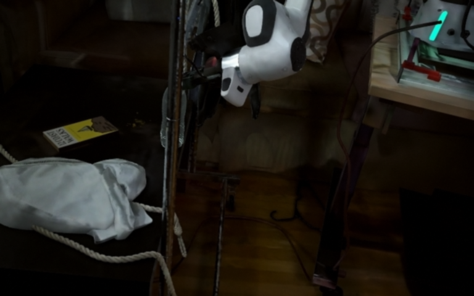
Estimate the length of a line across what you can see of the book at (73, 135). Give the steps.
Physical size ≈ 17.7 cm
Edge pixels: (49, 142), (113, 125)
Size in pixels = √((113 - 49)² + (142 - 125)²) = 66 px
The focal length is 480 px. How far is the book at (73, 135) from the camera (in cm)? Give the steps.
Depth = focal length × physical size / size in pixels = 480 × 17.7 / 66 = 128.7 cm
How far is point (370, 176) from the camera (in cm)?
200.6
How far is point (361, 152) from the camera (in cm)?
149.9
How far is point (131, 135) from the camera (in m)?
1.341
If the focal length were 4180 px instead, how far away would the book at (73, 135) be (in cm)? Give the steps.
Depth = focal length × physical size / size in pixels = 4180 × 17.7 / 66 = 1121.0 cm
